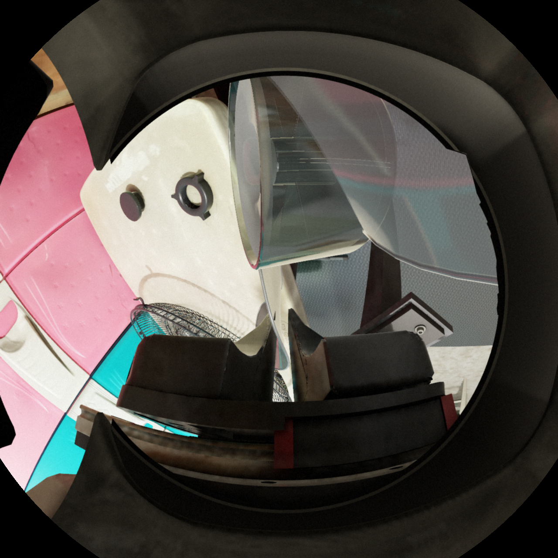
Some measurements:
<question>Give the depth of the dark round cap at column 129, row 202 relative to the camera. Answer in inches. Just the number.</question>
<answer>11.4</answer>
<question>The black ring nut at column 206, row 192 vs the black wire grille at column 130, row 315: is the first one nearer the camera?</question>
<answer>Yes.</answer>
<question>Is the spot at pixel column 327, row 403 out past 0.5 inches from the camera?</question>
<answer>Yes.</answer>
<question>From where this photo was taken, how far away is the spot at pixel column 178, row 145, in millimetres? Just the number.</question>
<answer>222</answer>
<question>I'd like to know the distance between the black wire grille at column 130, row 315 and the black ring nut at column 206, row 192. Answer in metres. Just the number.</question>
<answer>0.384</answer>
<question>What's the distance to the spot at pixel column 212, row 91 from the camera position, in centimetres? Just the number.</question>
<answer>75.2</answer>
